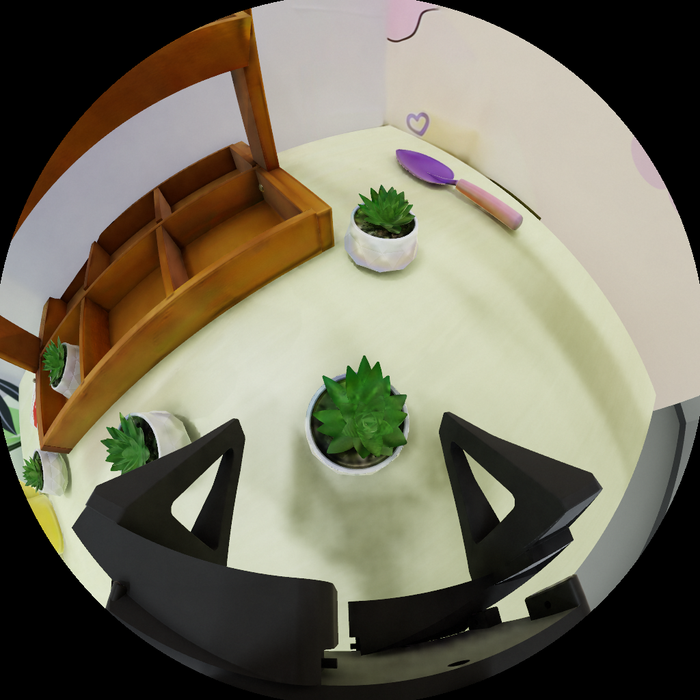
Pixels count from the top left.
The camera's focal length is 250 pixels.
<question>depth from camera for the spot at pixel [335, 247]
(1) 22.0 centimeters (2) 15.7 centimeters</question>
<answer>(1)</answer>
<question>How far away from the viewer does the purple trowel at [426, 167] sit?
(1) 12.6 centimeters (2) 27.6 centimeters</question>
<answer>(2)</answer>
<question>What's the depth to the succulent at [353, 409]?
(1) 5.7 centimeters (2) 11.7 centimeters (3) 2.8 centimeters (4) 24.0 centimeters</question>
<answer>(2)</answer>
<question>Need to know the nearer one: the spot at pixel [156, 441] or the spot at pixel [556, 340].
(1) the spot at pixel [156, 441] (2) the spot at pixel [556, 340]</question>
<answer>(1)</answer>
